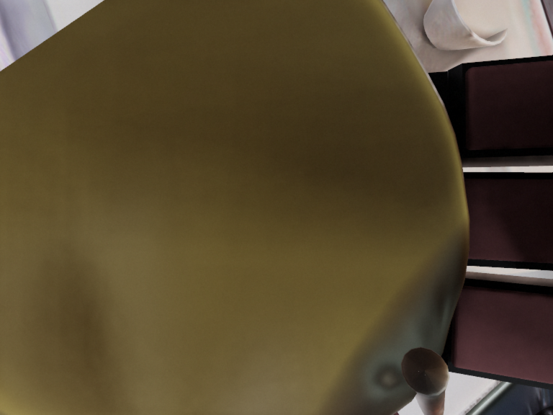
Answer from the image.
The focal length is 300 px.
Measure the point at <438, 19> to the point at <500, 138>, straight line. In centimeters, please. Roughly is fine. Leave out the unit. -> 20
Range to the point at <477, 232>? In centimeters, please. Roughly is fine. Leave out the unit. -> 9
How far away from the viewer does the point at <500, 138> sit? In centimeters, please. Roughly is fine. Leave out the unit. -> 8
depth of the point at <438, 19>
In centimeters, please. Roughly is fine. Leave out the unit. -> 23
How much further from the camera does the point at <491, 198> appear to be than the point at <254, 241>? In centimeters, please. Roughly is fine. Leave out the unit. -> 2
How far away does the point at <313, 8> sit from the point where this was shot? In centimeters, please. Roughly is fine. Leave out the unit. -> 7
